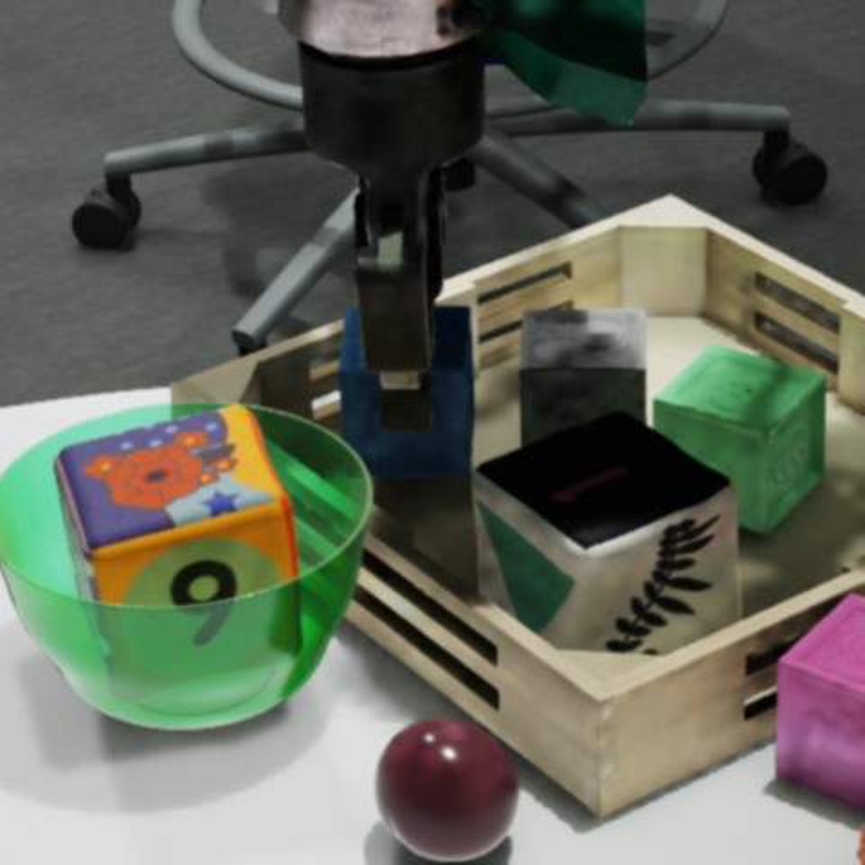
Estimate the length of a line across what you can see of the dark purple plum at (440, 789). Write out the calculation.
Actual span ≈ 5.2 cm
Endpoints: (374, 789), (518, 789)
Apparent span = 518 − 374 = 144 px
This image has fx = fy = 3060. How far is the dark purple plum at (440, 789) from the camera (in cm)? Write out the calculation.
Distance from the camera = focal length × actual span ÷ apparent span = 3060 × 5.2 ÷ 144 = 110.5 cm
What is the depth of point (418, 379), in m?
1.269
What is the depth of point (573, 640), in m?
1.178
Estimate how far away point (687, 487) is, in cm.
117.8
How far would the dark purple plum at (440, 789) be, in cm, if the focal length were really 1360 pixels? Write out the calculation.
Distance from the camera = focal length × actual span ÷ apparent span = 1360 × 5.2 ÷ 144 = 49.1 cm
